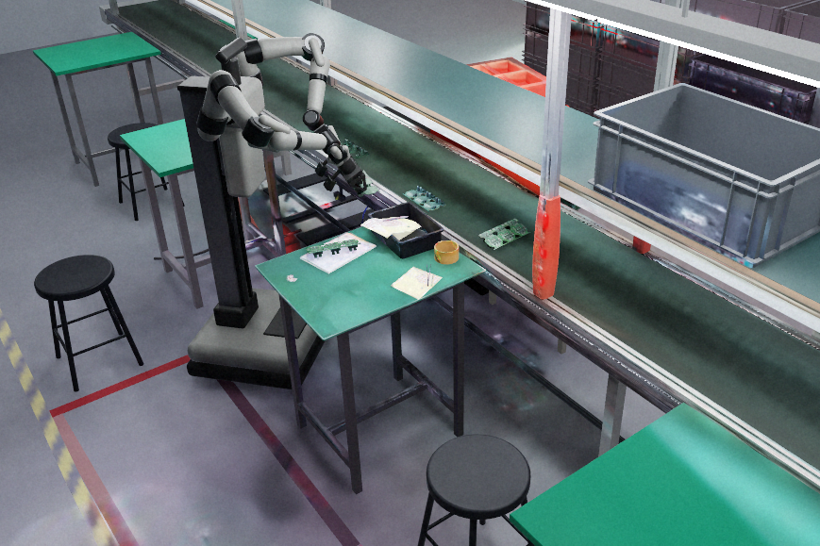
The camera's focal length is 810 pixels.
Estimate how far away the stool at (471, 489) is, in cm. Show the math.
Actual size ≈ 28.2 cm
Edge pixels: (428, 489), (529, 489)
Size in the image = 529 - 428 = 101 px
Depth = focal length · actual size / size in the image = 810 · 28.2 / 101 = 226.2 cm
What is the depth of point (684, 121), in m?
2.345
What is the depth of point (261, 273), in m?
2.685
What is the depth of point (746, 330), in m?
2.359
